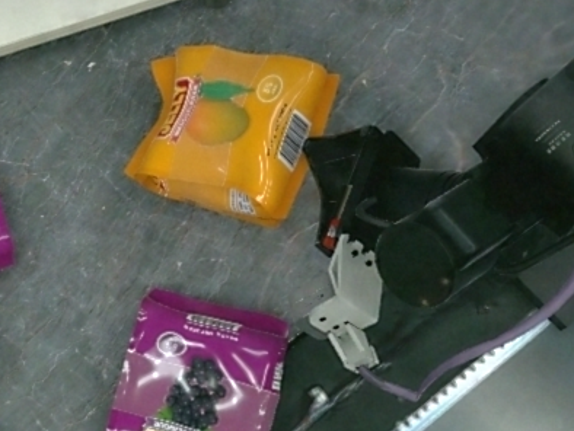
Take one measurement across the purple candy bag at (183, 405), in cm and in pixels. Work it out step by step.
Physical size ~ 13.9 cm
Edges: (118, 387), (270, 429)
Size in pixels = sqrt((270 - 118)**2 + (429 - 387)**2) = 158 px
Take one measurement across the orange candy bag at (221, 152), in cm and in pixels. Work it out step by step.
Physical size ~ 13.9 cm
Edges: (205, 208), (250, 53)
Size in pixels = sqrt((250 - 205)**2 + (208 - 53)**2) = 161 px
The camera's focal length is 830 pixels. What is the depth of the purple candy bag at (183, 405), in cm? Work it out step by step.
Depth = focal length * physical size / size in pixels = 830 * 13.9 / 158 = 73.0 cm
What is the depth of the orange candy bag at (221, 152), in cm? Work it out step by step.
Depth = focal length * physical size / size in pixels = 830 * 13.9 / 161 = 71.7 cm
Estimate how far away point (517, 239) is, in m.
0.524
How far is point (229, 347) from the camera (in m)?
0.722
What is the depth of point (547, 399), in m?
0.730
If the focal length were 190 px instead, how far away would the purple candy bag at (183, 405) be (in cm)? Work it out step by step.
Depth = focal length * physical size / size in pixels = 190 * 13.9 / 158 = 16.7 cm
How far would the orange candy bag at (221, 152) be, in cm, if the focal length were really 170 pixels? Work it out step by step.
Depth = focal length * physical size / size in pixels = 170 * 13.9 / 161 = 14.7 cm
